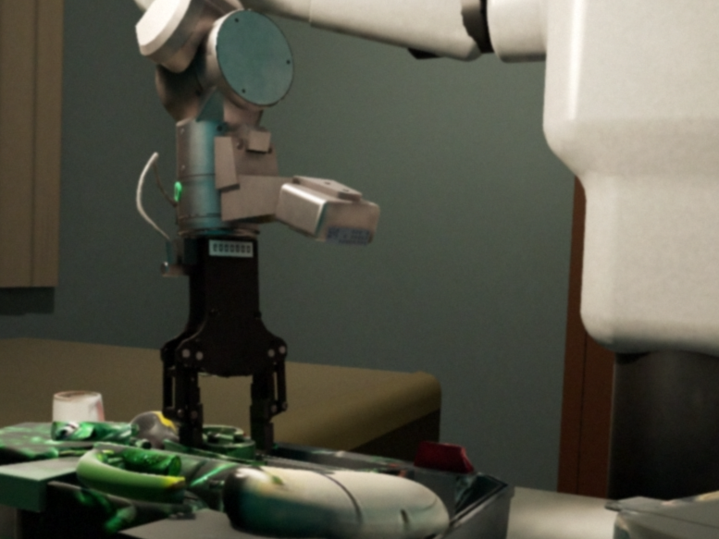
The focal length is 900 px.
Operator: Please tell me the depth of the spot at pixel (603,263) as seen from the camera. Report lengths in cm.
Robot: 78.0 cm
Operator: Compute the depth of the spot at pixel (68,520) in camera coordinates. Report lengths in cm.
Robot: 45.5 cm
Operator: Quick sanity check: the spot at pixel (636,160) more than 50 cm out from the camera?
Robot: Yes
